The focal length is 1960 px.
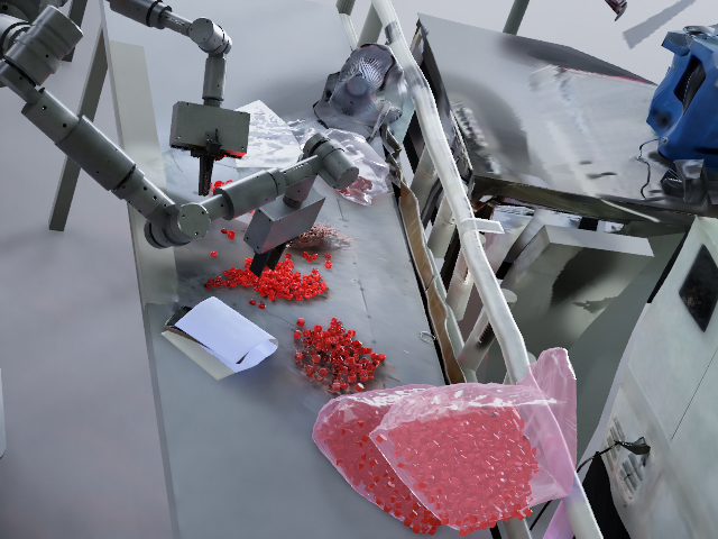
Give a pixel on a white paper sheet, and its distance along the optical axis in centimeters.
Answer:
[220,321], 352.4 centimeters

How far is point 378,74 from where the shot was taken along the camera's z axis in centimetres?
426.8

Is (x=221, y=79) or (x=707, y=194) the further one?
(x=707, y=194)

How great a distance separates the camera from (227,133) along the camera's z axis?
151.98 inches

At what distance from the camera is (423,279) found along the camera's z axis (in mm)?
3923

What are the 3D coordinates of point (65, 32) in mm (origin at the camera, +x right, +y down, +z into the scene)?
(-458, -371, 3062)

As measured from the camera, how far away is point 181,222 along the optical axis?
10.298ft

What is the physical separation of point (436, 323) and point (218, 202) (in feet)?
2.20

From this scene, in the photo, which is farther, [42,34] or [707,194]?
[707,194]

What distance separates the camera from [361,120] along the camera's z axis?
4.29 metres

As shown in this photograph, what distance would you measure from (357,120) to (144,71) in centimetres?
48.1

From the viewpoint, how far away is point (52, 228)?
5025mm

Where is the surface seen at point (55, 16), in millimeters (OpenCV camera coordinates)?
(-474, -395, 3060)

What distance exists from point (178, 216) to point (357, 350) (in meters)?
0.60

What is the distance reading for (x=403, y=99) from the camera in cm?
432.8

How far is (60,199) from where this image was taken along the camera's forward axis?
4.98 metres

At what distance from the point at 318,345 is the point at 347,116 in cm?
83.3

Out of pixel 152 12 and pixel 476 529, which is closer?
pixel 476 529
